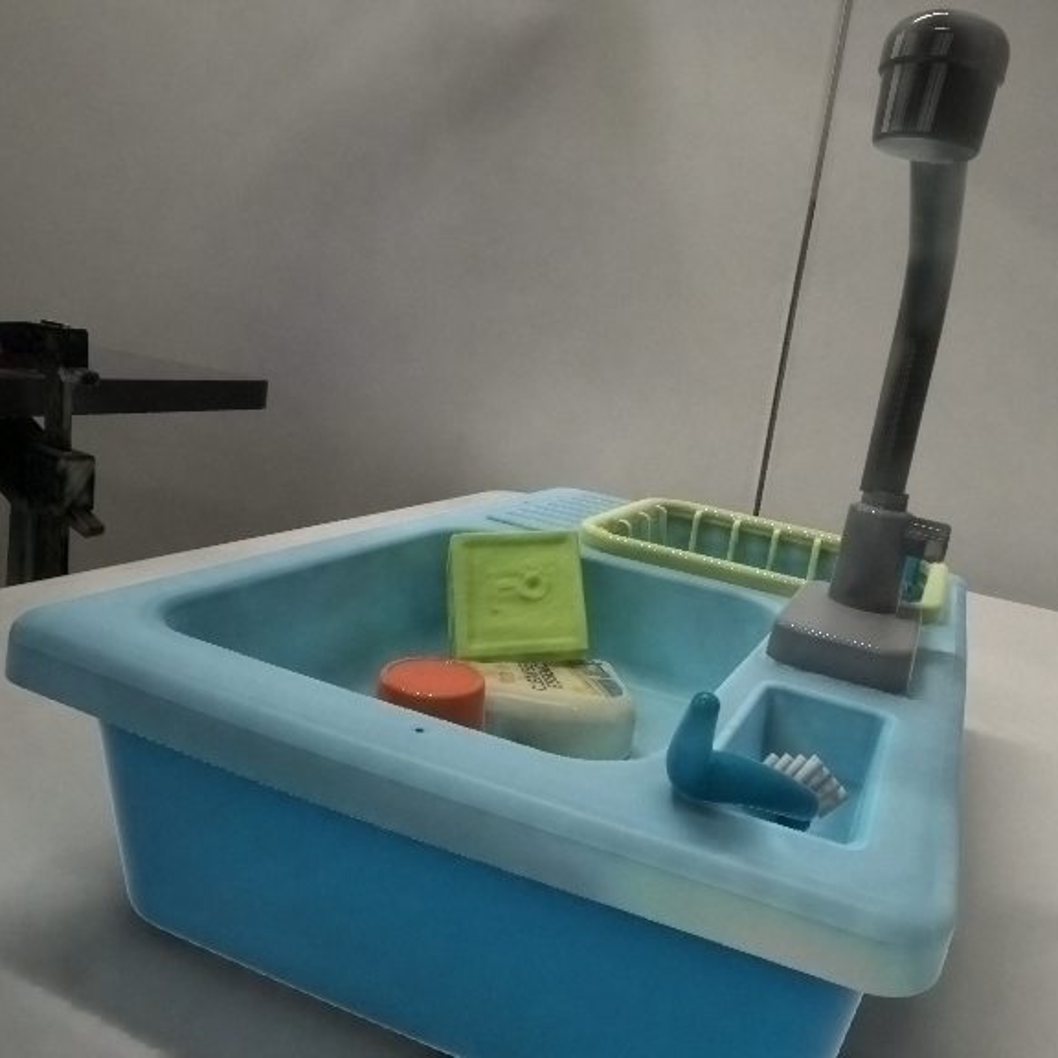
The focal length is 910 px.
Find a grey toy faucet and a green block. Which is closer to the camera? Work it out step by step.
Grey toy faucet: pixel (921, 127), depth ≈ 22.7 cm
Green block: pixel (504, 607), depth ≈ 37.7 cm
Compare the depths: 22.7 < 37.7
Closer: grey toy faucet
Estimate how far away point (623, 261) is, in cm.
103.5
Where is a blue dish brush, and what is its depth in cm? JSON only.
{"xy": [792, 801], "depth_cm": 22.7}
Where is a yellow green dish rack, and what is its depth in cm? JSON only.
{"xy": [641, 548], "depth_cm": 43.8}
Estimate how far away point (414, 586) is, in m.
0.427
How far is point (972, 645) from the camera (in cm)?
75.7
